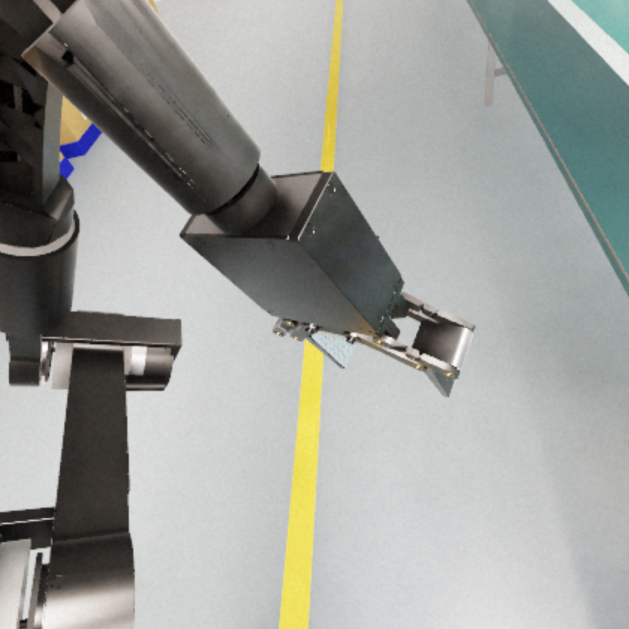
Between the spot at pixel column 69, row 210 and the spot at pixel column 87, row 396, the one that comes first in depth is the spot at pixel column 69, row 210.
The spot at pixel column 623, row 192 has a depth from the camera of 789 mm.
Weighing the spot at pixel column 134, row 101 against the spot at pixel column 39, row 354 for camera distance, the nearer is the spot at pixel column 134, row 101.
